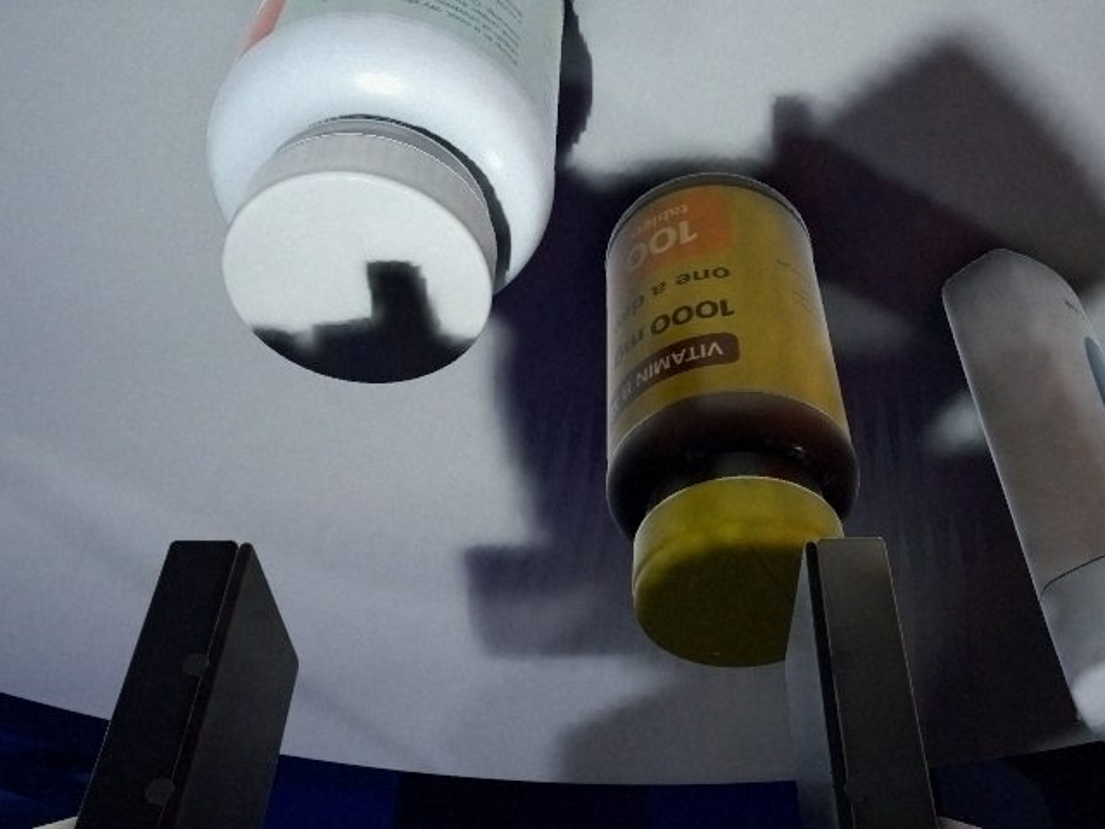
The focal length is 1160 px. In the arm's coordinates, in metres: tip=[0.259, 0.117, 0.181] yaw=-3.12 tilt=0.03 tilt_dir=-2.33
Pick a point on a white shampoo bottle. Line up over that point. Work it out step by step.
White shampoo bottle: pixel (1067, 482)
Spot straight below the gripper: above the picture
Offset right in the picture ≈ 0.098 m
Offset up in the picture ≈ -0.081 m
Picture right, in the arm's axes = (cos(yaw), sin(yaw)) = (cos(-3.12), sin(-3.12)) = (-1.000, -0.022)
Picture up, in the arm's axes = (-sin(yaw), cos(yaw)) = (0.022, -1.000)
Move = offset right × picture right + offset up × picture up = 0.098 × (-1.000, -0.022) + (-0.081) × (0.022, -1.000) = (-0.100, 0.079) m
New position = tip + move = (0.259, 0.117) + (-0.100, 0.079) = (0.159, 0.196) m
Length of the move = √((-0.100)² + 0.079²) = 0.127 m
Already lined up (within 0.02 m)? 0.127 ≥ 0.02, so no
